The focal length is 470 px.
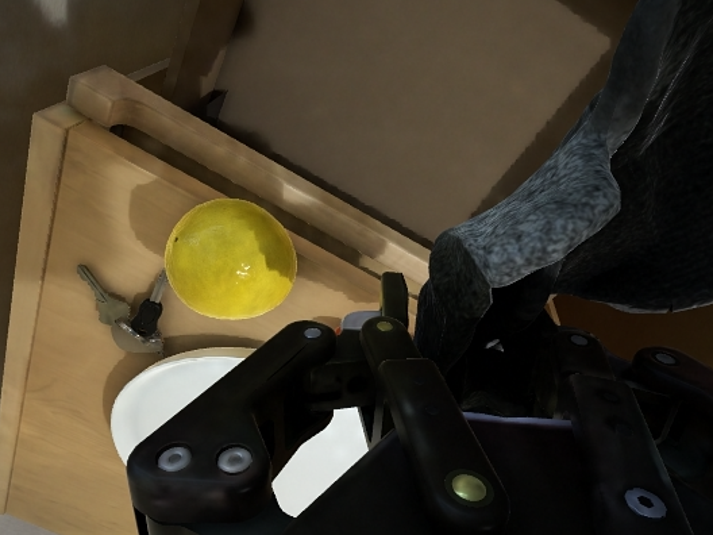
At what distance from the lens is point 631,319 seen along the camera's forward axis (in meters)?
0.44

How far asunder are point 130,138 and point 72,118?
3.6 centimetres

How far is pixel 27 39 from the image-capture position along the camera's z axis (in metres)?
0.38

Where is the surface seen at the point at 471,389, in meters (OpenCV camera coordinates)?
(0.033, 0.035, 0.136)

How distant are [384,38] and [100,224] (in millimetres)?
252

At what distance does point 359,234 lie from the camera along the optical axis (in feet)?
1.04

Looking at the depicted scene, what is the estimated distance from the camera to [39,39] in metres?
0.40

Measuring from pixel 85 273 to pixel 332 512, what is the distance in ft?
1.02

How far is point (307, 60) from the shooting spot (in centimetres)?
39.5

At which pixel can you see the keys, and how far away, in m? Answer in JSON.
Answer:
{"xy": [108, 303], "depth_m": 0.326}

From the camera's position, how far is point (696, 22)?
98 millimetres

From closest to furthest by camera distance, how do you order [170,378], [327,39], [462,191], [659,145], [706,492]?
[706,492], [659,145], [170,378], [327,39], [462,191]

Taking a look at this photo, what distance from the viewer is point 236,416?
3.44 inches

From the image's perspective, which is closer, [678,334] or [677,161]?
[677,161]

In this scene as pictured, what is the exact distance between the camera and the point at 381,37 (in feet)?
1.24

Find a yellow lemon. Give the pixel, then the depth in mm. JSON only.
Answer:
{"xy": [247, 277], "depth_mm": 232}

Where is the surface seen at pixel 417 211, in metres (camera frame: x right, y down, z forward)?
(0.058, -0.053, 0.457)

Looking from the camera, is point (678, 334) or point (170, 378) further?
point (678, 334)

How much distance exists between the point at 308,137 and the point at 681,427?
0.37 meters
